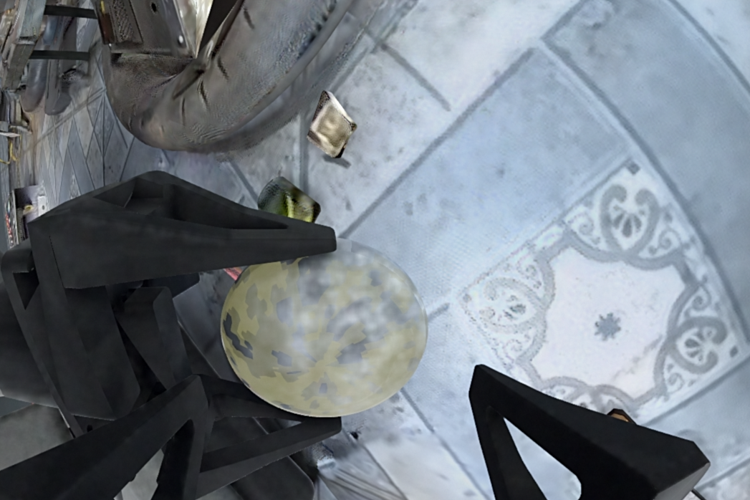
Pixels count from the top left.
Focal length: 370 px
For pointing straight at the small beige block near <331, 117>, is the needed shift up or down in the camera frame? Up.
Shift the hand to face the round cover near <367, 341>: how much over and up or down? 0.4 inches to the right; 0.5 inches up.
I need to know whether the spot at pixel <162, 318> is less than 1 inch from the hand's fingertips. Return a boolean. False
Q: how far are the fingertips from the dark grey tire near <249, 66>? Approx. 8.9 inches.
